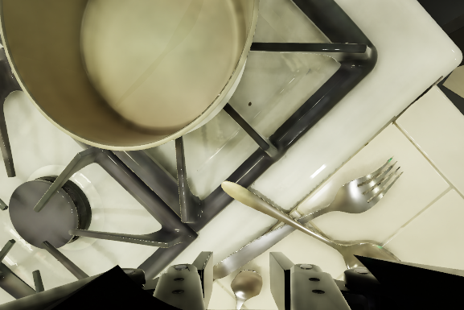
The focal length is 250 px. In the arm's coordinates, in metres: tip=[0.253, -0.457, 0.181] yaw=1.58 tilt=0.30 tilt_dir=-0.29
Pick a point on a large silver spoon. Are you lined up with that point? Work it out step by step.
Large silver spoon: pixel (266, 207)
Spot straight below the gripper: (249, 207)
Gap right in the picture ≈ 0.016 m
Gap up in the picture ≈ 0.006 m
Picture right, in the arm's axes = (cos(yaw), sin(yaw)) = (cos(1.58), sin(1.58)) = (-0.009, 1.000)
Picture up, in the arm's axes = (-sin(yaw), cos(yaw)) = (-1.000, -0.009)
Move = gap right × picture right + gap up × picture up = 0.016 × (-0.009, 1.000) + 0.006 × (-1.000, -0.009) = (-0.006, 0.016) m
Goal = tip + move = (0.253, -0.457) + (-0.006, 0.016) = (0.247, -0.441) m
Distance to move = √((-0.006)² + 0.016²) = 0.017 m
Lined up (within 0.02 m)? 0.017 < 0.02, so yes
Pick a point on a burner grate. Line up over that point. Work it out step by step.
Burner grate: pixel (173, 234)
Spot straight below the gripper: (249, 207)
Gap right in the picture ≈ -0.075 m
Gap up in the picture ≈ -0.026 m
Picture right, in the arm's axes = (cos(yaw), sin(yaw)) = (cos(1.58), sin(1.58)) = (-0.009, 1.000)
Picture up, in the arm's axes = (-sin(yaw), cos(yaw)) = (-1.000, -0.009)
Move = gap right × picture right + gap up × picture up = -0.075 × (-0.009, 1.000) + (-0.026) × (-1.000, -0.009) = (0.027, -0.075) m
Goal = tip + move = (0.253, -0.457) + (0.027, -0.075) = (0.280, -0.532) m
Distance to move = √(0.027² + (-0.075)²) = 0.080 m
Lined up before the move (within 0.02 m)? 0.080 ≥ 0.02, so no
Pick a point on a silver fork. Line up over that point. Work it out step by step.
Silver fork: pixel (353, 196)
Spot straight below the gripper: (249, 207)
Gap right in the picture ≈ 0.088 m
Gap up in the picture ≈ 0.022 m
Picture right, in the arm's axes = (cos(yaw), sin(yaw)) = (cos(1.58), sin(1.58)) = (-0.009, 1.000)
Picture up, in the arm's axes = (-sin(yaw), cos(yaw)) = (-1.000, -0.009)
Move = gap right × picture right + gap up × picture up = 0.088 × (-0.009, 1.000) + 0.022 × (-1.000, -0.009) = (-0.023, 0.088) m
Goal = tip + move = (0.253, -0.457) + (-0.023, 0.088) = (0.230, -0.369) m
Distance to move = √((-0.023)² + 0.088²) = 0.091 m
Lined up before the move (within 0.02 m)? 0.091 ≥ 0.02, so no
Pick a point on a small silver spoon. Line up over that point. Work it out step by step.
Small silver spoon: pixel (245, 291)
Spot straight below the gripper: (249, 207)
Gap right in the picture ≈ -0.003 m
Gap up in the picture ≈ -0.086 m
Picture right, in the arm's axes = (cos(yaw), sin(yaw)) = (cos(1.58), sin(1.58)) = (-0.009, 1.000)
Picture up, in the arm's axes = (-sin(yaw), cos(yaw)) = (-1.000, -0.009)
Move = gap right × picture right + gap up × picture up = -0.003 × (-0.009, 1.000) + (-0.086) × (-1.000, -0.009) = (0.086, -0.002) m
Goal = tip + move = (0.253, -0.457) + (0.086, -0.002) = (0.339, -0.459) m
Distance to move = √(0.086² + (-0.002)²) = 0.086 m
Lined up before the move (within 0.02 m)? 0.086 ≥ 0.02, so no
